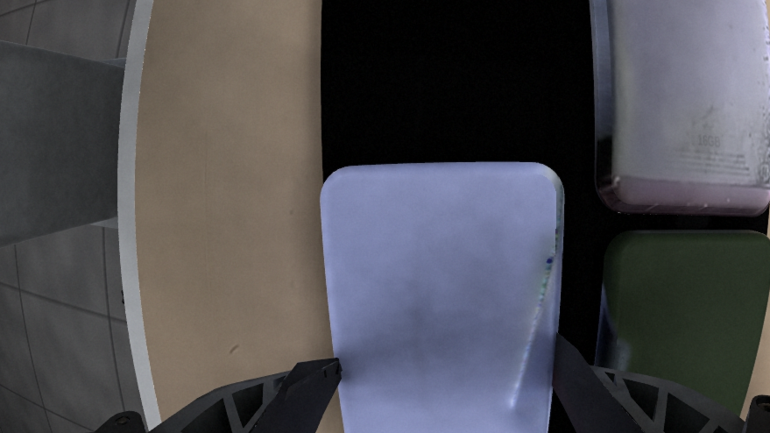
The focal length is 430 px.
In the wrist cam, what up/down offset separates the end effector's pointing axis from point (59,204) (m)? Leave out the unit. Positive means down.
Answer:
-0.050
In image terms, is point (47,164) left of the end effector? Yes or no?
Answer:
Yes.
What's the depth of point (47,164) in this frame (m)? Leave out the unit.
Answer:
0.147
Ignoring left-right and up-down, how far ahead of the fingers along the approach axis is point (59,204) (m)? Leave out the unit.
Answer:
0.050
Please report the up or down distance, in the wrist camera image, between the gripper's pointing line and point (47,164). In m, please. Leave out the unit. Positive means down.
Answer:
-0.071
